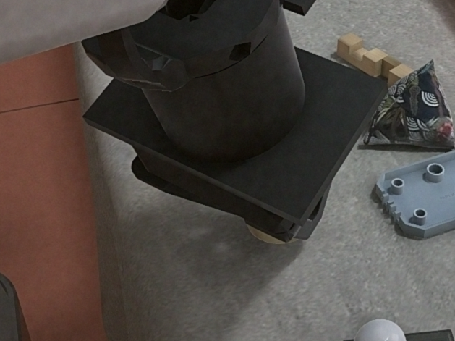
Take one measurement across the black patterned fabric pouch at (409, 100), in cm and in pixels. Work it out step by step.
Physical size ~ 3.9 cm
Edge pixels: (407, 144), (411, 72)
Size in pixels = sqrt((411 - 407)**2 + (144 - 72)**2) = 72 px
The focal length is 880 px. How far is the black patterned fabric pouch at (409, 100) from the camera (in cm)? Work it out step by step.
Distance = focal length * physical size / size in pixels = 880 * 3.9 / 72 = 47.7 cm
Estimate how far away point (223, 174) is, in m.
0.322
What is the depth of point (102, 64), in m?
0.270
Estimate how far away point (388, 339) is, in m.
0.354
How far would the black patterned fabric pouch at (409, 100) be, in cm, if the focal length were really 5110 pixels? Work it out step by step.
Distance = focal length * physical size / size in pixels = 5110 * 3.9 / 72 = 276.8 cm
